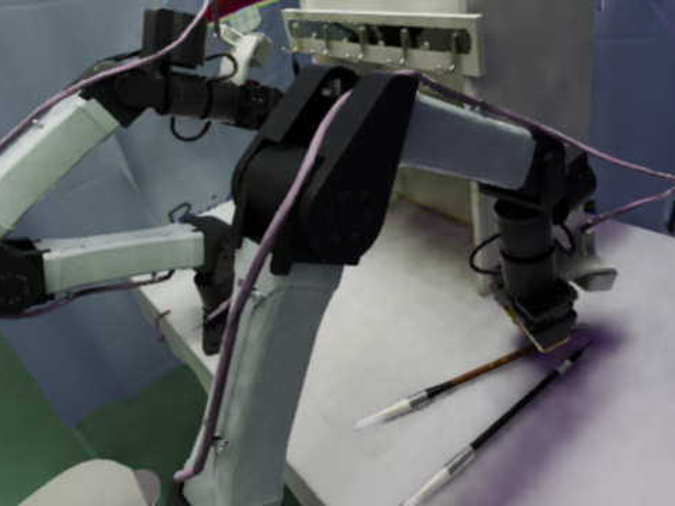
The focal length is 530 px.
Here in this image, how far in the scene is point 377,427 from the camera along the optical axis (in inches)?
23.75

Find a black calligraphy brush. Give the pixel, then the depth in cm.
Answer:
(521,404), 57.4 cm

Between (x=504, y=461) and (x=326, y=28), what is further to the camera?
(x=326, y=28)

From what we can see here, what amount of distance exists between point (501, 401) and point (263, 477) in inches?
12.50

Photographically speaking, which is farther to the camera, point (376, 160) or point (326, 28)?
point (326, 28)

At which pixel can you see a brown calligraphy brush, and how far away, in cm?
(439, 391), 61.4 cm

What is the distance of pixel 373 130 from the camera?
31.4 centimetres

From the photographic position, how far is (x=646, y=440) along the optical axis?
51.9cm

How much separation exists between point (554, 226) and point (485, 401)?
1.088 ft

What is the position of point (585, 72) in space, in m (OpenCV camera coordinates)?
(0.346, -0.252, 0.710)

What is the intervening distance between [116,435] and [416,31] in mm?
1570

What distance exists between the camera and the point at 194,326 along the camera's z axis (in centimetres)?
82.8

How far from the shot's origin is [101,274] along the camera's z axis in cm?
68.4

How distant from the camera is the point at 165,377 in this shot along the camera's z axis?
1.874 m

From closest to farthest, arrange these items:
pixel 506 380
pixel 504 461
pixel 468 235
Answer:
pixel 504 461, pixel 506 380, pixel 468 235

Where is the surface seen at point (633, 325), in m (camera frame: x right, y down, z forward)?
(0.368, 0.090, 0.644)

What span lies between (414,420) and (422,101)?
0.380m

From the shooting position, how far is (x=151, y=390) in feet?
6.028

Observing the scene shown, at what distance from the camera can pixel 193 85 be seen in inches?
26.69
